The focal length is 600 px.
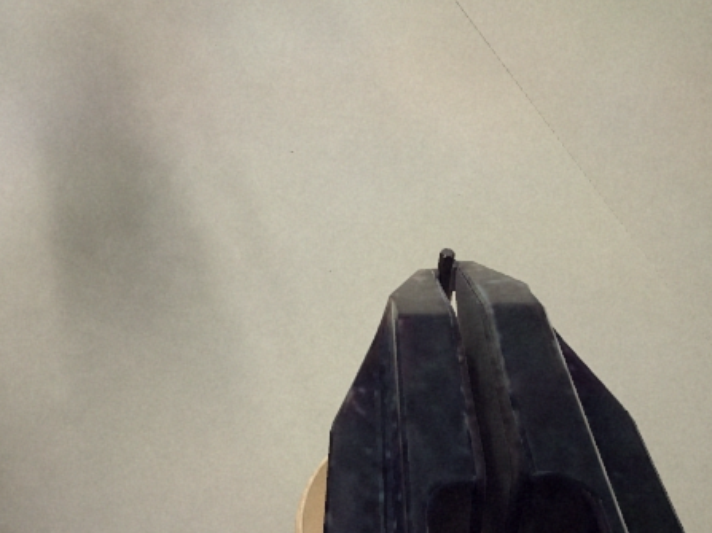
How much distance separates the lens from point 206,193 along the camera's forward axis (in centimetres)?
40.2

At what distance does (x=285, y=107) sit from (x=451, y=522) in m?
0.422

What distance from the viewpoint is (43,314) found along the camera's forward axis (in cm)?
34.9

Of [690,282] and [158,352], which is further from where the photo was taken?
[690,282]

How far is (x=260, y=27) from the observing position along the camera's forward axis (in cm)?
50.5

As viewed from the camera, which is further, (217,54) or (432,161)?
(217,54)

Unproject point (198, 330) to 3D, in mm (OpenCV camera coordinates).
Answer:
(-90, 36, 344)

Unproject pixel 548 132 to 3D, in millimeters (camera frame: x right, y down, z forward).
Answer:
(139, -97, 438)

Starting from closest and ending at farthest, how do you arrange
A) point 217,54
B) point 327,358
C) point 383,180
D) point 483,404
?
1. point 483,404
2. point 327,358
3. point 383,180
4. point 217,54

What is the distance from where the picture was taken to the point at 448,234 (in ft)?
1.264

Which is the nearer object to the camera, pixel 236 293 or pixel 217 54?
pixel 236 293

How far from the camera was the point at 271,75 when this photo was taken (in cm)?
47.1

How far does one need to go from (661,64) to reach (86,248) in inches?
17.73

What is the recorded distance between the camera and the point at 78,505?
11.41 inches

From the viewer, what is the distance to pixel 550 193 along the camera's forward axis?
1.331 ft

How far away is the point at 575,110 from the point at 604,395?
425mm

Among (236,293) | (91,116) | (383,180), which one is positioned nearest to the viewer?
(236,293)

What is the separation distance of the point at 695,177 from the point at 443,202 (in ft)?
0.577

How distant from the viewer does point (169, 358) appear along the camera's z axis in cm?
33.4

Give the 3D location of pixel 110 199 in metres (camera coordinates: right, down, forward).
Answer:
(-0.162, -0.044, 0.398)

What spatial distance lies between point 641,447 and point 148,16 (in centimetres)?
54.4

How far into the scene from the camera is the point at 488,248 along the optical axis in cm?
37.9

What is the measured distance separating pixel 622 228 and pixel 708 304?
68mm
